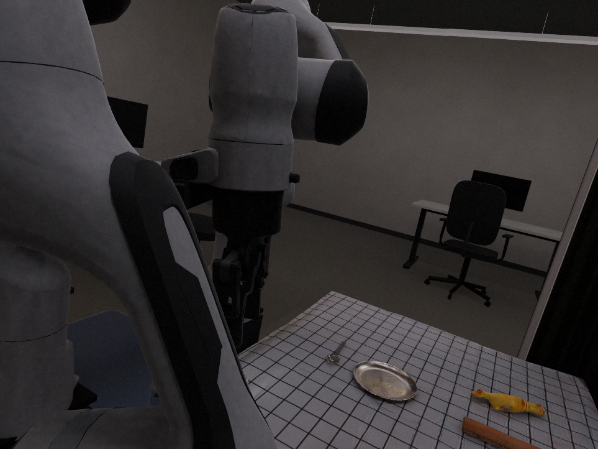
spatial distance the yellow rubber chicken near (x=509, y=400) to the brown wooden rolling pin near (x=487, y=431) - 0.142 m.
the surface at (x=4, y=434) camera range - 0.555 m.
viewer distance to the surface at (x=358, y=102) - 0.460 m.
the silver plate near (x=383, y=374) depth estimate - 0.908 m.
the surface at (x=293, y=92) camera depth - 0.398 m.
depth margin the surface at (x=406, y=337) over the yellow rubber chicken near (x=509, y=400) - 0.269 m.
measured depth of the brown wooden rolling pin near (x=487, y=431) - 0.742 m.
